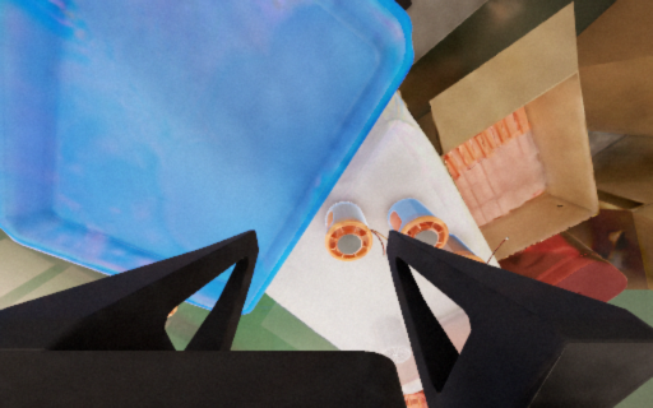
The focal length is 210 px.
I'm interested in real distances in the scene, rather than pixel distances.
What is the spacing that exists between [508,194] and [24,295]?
4.386 feet

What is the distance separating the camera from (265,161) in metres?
0.198

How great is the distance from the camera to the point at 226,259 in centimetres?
7.8

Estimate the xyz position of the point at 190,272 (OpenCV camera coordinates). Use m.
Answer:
(-0.039, 0.020, 0.059)

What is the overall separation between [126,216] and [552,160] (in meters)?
1.119

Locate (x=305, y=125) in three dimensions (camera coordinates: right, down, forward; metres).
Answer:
(-0.019, -0.071, 0.185)

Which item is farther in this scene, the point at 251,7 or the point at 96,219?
the point at 96,219

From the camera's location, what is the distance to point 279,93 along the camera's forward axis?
0.174 metres

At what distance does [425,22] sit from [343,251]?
0.772m

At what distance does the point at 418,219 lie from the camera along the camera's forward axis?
23.1 cm

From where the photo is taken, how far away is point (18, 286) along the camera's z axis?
352 millimetres

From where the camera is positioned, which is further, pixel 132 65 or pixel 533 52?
pixel 533 52

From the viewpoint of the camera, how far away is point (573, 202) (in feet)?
2.409

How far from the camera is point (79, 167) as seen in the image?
19.7cm

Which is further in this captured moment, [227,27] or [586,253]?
[586,253]

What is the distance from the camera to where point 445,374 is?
71mm

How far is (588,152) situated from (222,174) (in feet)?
3.082

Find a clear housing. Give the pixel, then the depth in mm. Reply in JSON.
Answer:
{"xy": [338, 208], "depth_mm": 268}
